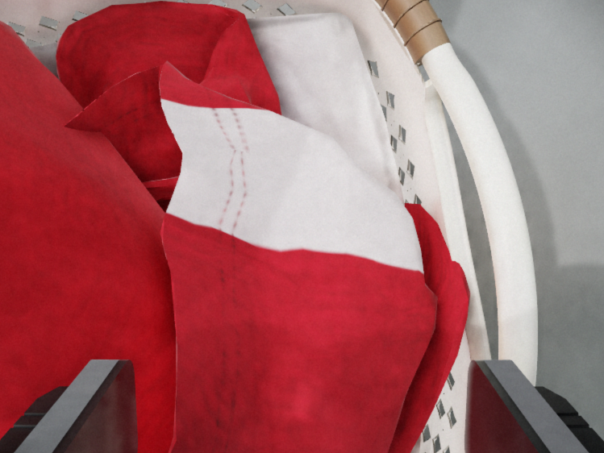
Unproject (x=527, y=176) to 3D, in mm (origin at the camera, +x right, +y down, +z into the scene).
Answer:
(105, -23, 317)

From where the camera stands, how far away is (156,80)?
210mm

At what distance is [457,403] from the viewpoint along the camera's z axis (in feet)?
0.753

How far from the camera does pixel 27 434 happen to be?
103 mm

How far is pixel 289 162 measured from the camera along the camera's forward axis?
0.630 feet

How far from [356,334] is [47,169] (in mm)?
85

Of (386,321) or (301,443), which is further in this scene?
(386,321)

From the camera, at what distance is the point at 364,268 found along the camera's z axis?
190mm

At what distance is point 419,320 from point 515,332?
0.027m

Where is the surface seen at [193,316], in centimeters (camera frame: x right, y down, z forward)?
(-2.5, 2.1, 15.8)

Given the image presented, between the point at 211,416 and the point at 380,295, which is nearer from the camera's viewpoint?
the point at 211,416

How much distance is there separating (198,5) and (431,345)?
140 mm

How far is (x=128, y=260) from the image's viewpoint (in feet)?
0.525

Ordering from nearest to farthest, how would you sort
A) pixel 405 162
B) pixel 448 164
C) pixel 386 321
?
pixel 386 321, pixel 448 164, pixel 405 162

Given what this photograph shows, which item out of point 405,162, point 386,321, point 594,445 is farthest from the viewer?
point 405,162

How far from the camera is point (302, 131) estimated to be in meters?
0.197

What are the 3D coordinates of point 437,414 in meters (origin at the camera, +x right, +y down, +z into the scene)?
(0.051, 0.071, 0.257)

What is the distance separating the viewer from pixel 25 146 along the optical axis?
16.0 cm

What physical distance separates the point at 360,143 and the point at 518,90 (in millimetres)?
116

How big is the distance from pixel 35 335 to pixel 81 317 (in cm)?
1.1

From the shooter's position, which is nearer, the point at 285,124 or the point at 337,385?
the point at 337,385

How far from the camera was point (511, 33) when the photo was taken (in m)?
0.321

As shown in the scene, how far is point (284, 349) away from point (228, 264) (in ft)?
0.084
